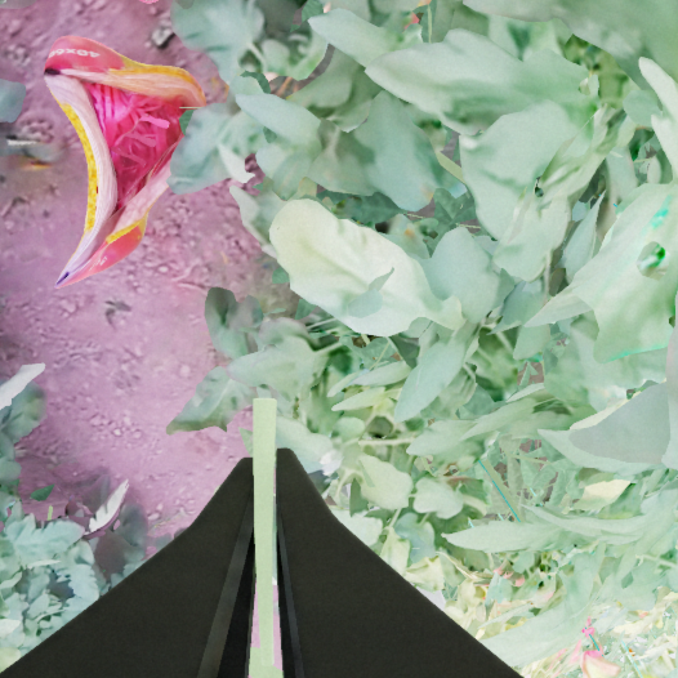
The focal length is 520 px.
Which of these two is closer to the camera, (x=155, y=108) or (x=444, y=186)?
(x=444, y=186)

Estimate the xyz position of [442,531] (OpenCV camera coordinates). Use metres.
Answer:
(0.126, 0.224, 0.570)

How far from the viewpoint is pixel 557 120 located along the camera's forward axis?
0.265 metres

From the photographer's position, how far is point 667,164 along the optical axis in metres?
0.352

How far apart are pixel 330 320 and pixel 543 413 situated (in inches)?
10.74

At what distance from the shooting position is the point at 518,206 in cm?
29.2

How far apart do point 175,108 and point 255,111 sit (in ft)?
1.533

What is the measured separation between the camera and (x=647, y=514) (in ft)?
1.090

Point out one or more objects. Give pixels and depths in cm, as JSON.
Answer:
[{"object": "tomato plant", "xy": [335, 257], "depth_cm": 34.1}, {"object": "small green side shoot", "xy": [271, 677], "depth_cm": 9.1}]

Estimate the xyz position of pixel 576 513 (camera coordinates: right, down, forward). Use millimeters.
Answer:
(202, 143, 385)

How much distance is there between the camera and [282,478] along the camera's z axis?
8.4 centimetres

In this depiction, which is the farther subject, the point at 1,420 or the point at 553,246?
the point at 1,420

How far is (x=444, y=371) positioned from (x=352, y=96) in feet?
1.015

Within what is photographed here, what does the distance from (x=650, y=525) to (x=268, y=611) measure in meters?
0.376

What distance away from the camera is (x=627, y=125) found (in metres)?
0.292

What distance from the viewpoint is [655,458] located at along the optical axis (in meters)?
0.181

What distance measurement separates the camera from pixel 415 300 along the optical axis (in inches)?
13.68

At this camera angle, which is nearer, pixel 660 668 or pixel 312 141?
pixel 312 141
